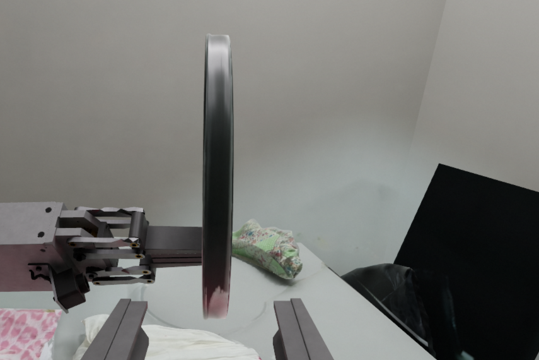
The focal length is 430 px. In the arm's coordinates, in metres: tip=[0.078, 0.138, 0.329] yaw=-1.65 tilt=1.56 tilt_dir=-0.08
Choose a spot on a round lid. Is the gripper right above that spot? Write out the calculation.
Round lid: at (214, 143)
Where the gripper would land: below the picture
Gap right in the picture ≈ -0.009 m
Gap up in the picture ≈ 0.029 m
Picture right, in the arm's axes = (cos(yaw), sin(yaw)) = (cos(-1.65), sin(-1.65)) = (-0.079, -0.997)
Picture up, in the arm's axes = (-sin(yaw), cos(yaw)) = (0.997, -0.079)
Move = gap right × picture right + gap up × picture up = -0.009 × (-0.079, -0.997) + 0.029 × (0.997, -0.079) = (0.030, 0.007) m
Goal = tip + move = (0.078, 0.138) + (0.030, 0.007) = (0.108, 0.145) m
Distance to move = √(0.030² + 0.007²) = 0.031 m
Lined up (within 0.02 m)? 0.031 ≥ 0.02, so no
